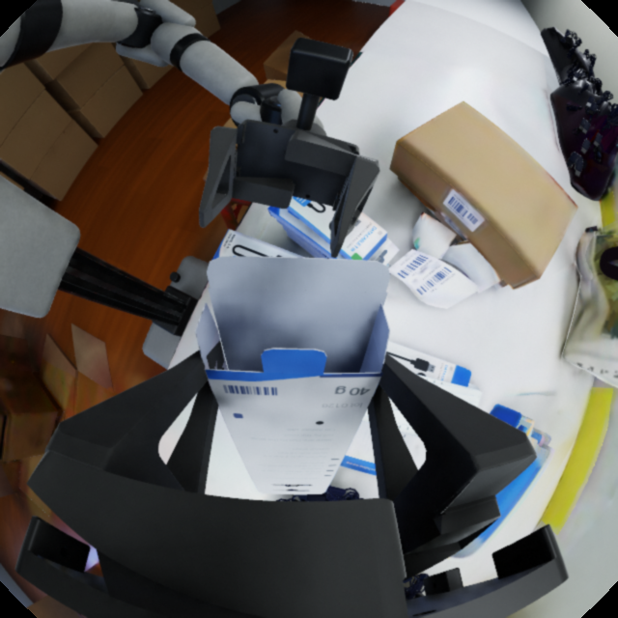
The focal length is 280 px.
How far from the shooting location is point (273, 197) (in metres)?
0.229

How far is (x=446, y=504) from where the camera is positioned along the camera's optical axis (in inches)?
1.90

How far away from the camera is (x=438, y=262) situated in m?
0.402

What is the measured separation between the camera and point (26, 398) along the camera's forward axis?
38.22 inches

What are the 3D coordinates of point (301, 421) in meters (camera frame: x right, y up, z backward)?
(-0.003, -0.049, -0.117)

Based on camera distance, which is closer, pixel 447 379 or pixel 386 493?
pixel 386 493

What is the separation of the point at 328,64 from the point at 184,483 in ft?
0.786

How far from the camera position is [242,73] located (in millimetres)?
266

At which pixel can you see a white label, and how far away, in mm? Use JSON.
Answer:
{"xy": [417, 274], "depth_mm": 407}

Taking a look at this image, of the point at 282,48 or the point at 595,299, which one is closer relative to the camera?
the point at 595,299

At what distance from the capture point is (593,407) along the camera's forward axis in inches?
13.39

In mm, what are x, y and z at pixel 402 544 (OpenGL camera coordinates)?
(28, -71, -62)

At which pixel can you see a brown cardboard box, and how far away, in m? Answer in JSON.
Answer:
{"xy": [25, 433], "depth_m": 0.887}

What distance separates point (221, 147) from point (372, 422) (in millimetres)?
191

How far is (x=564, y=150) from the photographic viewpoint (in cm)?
46.8

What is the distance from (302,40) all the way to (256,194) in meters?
0.135

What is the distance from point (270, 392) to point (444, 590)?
9.3 centimetres

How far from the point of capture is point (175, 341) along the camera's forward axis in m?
1.033

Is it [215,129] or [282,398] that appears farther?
[215,129]
